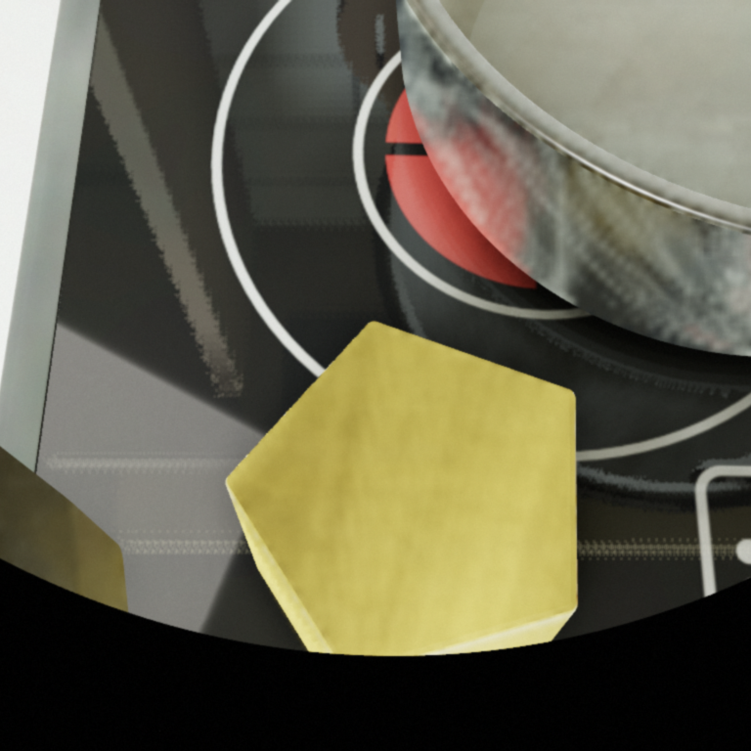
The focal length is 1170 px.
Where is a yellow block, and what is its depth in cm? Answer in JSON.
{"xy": [340, 513], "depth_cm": 12.7}
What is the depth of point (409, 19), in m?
0.158
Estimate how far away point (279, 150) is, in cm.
19.2
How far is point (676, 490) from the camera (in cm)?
17.1
